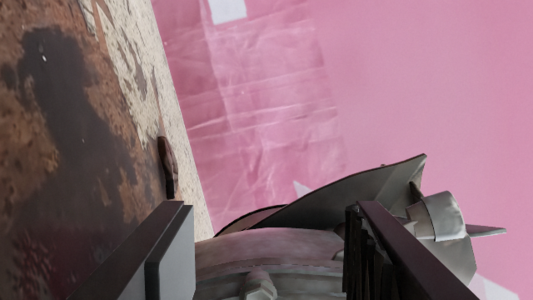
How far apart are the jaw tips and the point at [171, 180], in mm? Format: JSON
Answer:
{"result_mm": 324}
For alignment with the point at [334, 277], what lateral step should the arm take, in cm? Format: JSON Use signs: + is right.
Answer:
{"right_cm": 2.8}
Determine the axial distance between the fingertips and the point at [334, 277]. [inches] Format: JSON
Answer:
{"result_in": 2.1}
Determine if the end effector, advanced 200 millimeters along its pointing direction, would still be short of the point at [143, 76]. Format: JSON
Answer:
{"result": true}
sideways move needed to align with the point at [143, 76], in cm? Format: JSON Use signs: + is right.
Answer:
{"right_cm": -12.6}
